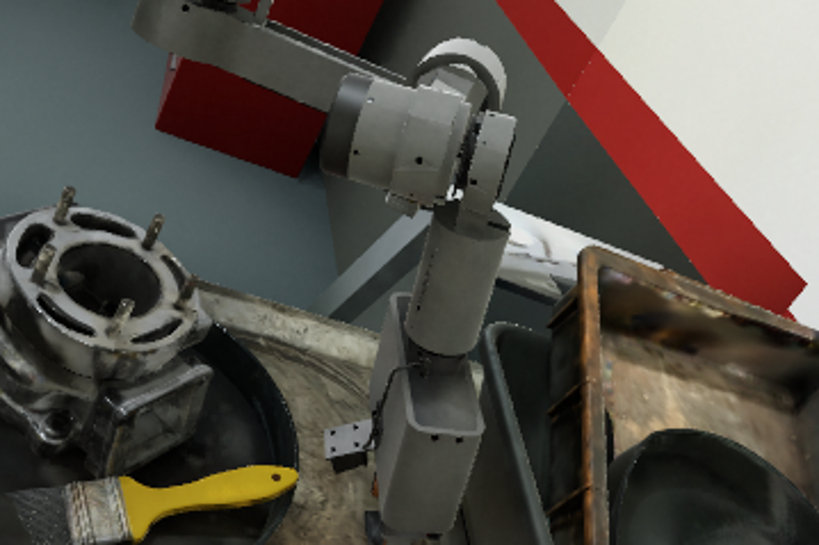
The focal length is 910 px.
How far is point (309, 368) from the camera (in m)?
0.798
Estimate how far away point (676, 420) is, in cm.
73.5
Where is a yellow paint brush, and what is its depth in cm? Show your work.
Pixel: (106, 527)
Endpoints: (23, 528), (294, 486)
Span in pixels = √((294 − 23)² + (528 − 486)²) = 274 px
Real span ≈ 16.4 cm
Distance = focal length × real span / span in pixels = 910 × 16.4 / 274 = 54.5 cm
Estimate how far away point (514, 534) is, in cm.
60.2
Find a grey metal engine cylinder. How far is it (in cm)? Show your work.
Pixel: (96, 365)
Endpoints: (25, 209), (154, 458)
Span in pixels = √((154 − 25)² + (458 − 209)²) = 280 px
Real span ≈ 18.3 cm
Distance = focal length × real span / span in pixels = 910 × 18.3 / 280 = 59.5 cm
